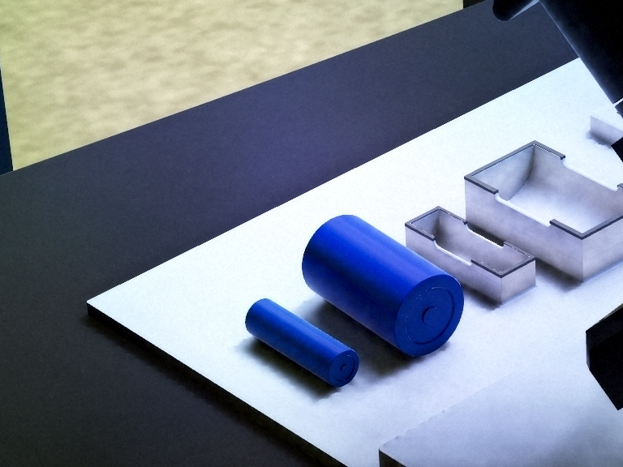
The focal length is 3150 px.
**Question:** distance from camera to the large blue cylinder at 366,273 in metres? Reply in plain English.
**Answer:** The large blue cylinder at 366,273 sits about 1.161 metres away.

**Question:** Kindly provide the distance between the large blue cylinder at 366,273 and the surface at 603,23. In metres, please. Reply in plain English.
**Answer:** Roughly 0.162 metres.

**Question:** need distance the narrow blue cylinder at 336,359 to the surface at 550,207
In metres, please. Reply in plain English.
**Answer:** My estimate is 0.144 metres.

